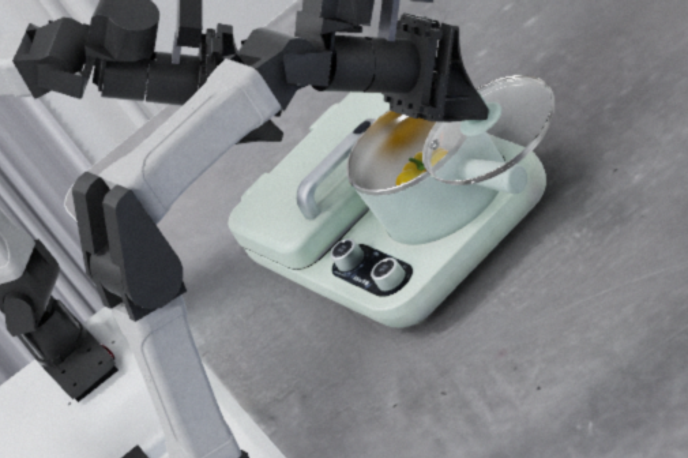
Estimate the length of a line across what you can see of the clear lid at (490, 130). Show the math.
Physical size ≈ 15.6 cm
Endpoints: (433, 178), (547, 84)
Size in the image = √((547 − 433)² + (178 − 84)²) = 148 px
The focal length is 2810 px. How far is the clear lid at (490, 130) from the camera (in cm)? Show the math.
Depth = focal length × physical size / size in the image = 2810 × 15.6 / 148 = 296.2 cm
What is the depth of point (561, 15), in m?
3.426
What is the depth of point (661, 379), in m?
2.838
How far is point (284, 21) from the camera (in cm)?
378.8
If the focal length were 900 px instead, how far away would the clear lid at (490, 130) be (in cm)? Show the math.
Depth = focal length × physical size / size in the image = 900 × 15.6 / 148 = 94.9 cm
